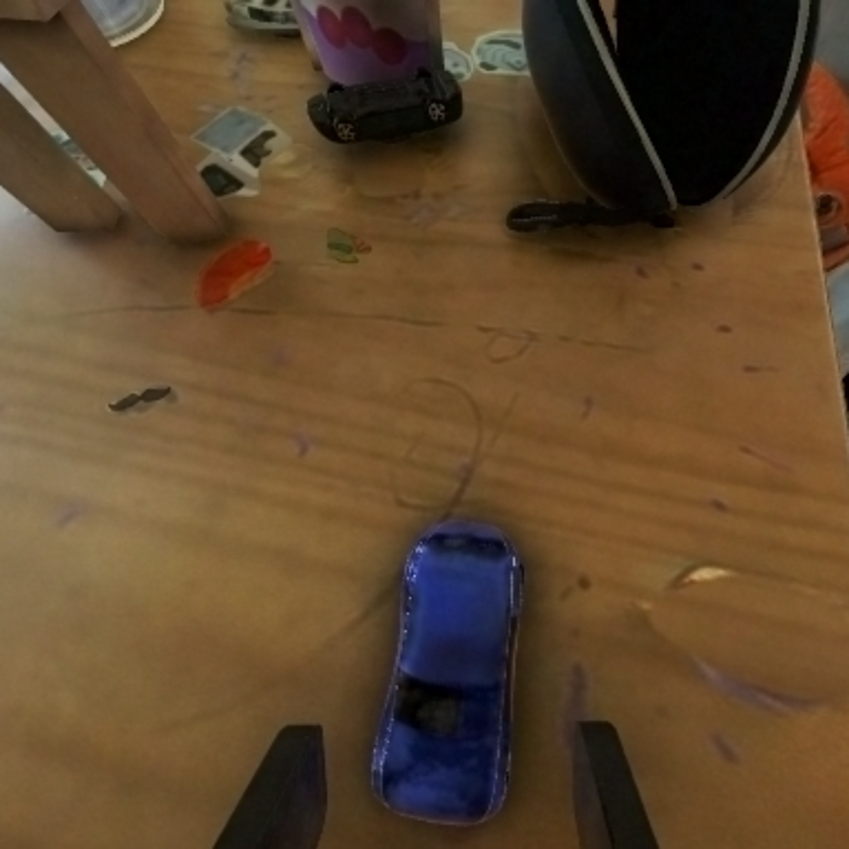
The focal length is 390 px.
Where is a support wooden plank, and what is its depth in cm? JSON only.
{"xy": [56, 69], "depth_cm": 11.5}
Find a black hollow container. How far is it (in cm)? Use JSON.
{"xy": [715, 87], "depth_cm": 18.3}
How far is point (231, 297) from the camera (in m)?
0.16
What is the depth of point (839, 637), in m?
0.12
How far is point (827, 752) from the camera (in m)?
0.11
